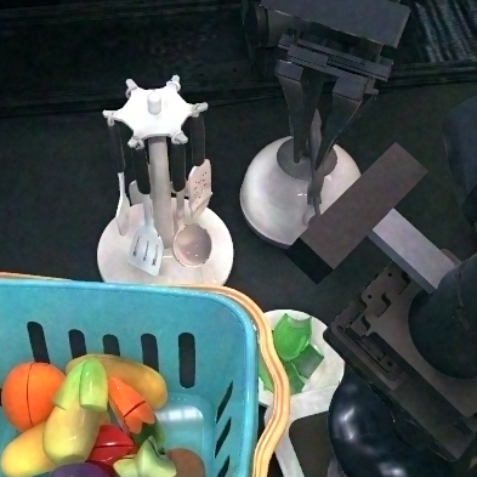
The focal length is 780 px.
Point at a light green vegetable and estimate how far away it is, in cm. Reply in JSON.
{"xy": [87, 375], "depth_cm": 61.1}
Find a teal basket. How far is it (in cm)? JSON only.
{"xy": [226, 356], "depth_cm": 61.6}
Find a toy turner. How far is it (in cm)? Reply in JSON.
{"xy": [137, 163], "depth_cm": 61.5}
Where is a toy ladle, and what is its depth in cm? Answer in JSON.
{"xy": [183, 242], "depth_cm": 71.7}
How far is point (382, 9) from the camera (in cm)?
48.3
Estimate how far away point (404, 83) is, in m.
0.900
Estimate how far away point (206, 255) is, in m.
0.712
